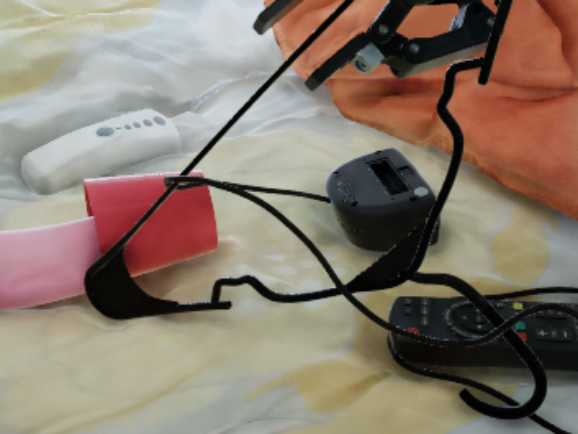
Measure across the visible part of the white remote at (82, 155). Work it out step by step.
Physical size ≈ 13.7 cm
Edge pixels: (22, 175), (175, 126)
Size in pixels = √((175 − 22)² + (175 − 126)²) = 161 px
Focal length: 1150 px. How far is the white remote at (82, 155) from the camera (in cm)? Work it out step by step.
Depth = focal length × physical size ÷ size in pixels = 1150 × 13.7 ÷ 161 = 97.9 cm
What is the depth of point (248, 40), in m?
1.269
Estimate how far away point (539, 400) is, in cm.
61.6
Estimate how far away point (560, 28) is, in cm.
98.9
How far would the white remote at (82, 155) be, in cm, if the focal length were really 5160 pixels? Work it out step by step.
Depth = focal length × physical size ÷ size in pixels = 5160 × 13.7 ÷ 161 = 439.1 cm
